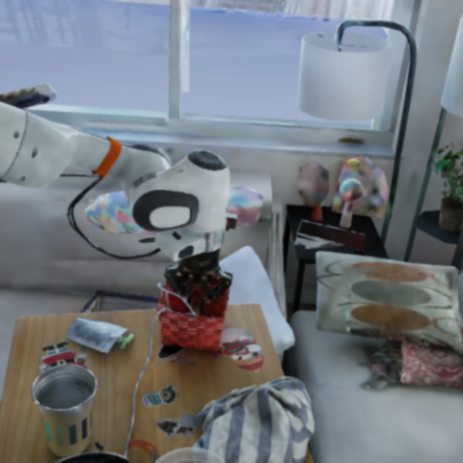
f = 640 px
The bigger of the two, the cushion at (397, 304) or the striped cup at (64, 412), is the cushion.
